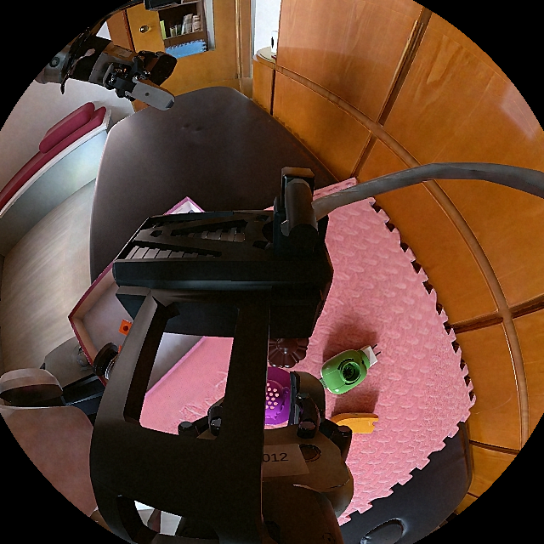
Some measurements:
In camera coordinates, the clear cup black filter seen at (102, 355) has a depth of 8.0 inches.
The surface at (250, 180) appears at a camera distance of 15.8 inches.
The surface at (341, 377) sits 9.4 inches from the camera.
